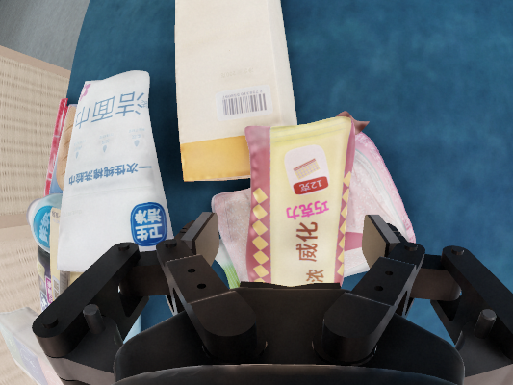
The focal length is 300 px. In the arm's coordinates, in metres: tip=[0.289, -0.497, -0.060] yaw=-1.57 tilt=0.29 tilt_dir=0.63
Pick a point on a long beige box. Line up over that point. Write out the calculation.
Long beige box: at (251, 55)
Spot straight below the gripper: (297, 223)
Offset right in the picture ~ -0.030 m
Offset up in the picture ~ 0.106 m
Picture right, in the arm's axes = (cos(yaw), sin(yaw)) = (cos(-1.57), sin(-1.57)) = (0.001, -1.000)
Picture up, in the arm's axes = (-sin(yaw), cos(yaw)) = (1.000, 0.001)
Move = offset right * picture right + offset up * picture up = -0.030 * (0.001, -1.000) + 0.106 * (1.000, 0.001) = (0.106, 0.030) m
Target = tip + move = (0.289, -0.497) + (0.106, 0.030) = (0.395, -0.467) m
Length of the move = sqrt(0.106**2 + 0.030**2) = 0.110 m
Lined up before the move (within 0.02 m)? 0.110 >= 0.02, so no
